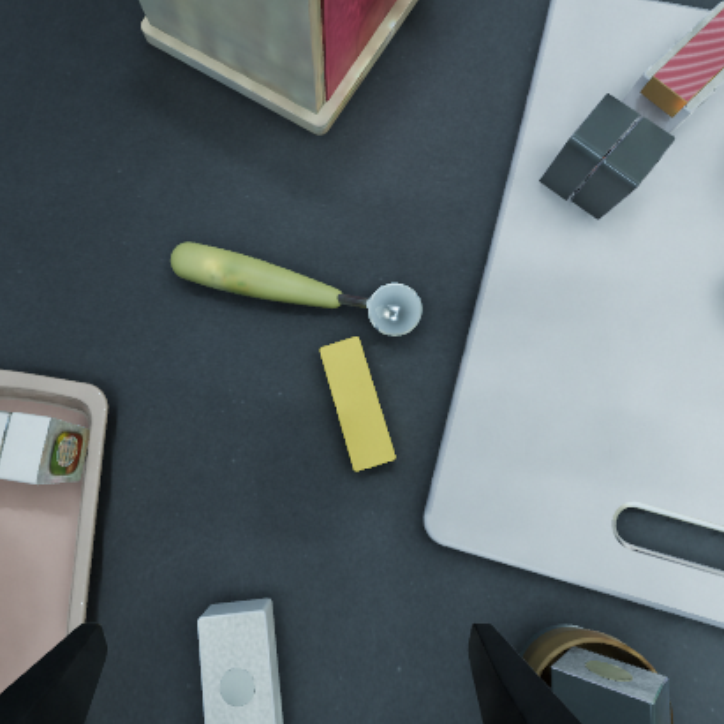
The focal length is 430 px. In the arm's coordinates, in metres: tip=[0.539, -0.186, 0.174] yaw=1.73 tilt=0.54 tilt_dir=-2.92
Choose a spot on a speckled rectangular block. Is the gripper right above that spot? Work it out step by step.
Speckled rectangular block: at (245, 649)
Spot straight below the gripper: (320, 529)
Error right in the picture ≈ -0.037 m
Error up in the picture ≈ -0.057 m
Picture right, in the arm's axes = (cos(yaw), sin(yaw)) = (cos(1.73), sin(1.73)) = (-0.159, 0.987)
Picture up, in the arm's axes = (-sin(yaw), cos(yaw)) = (-0.987, -0.159)
Move = error right · picture right + error up · picture up = -0.037 · (-0.159, 0.987) + (-0.057) · (-0.987, -0.159) = (0.062, -0.027) m
Goal = tip + move = (0.539, -0.186) + (0.062, -0.027) = (0.601, -0.213) m
Distance to move = √(0.062² + (-0.027)²) = 0.068 m
Lined up (within 0.02 m)? 0.068 ≥ 0.02, so no
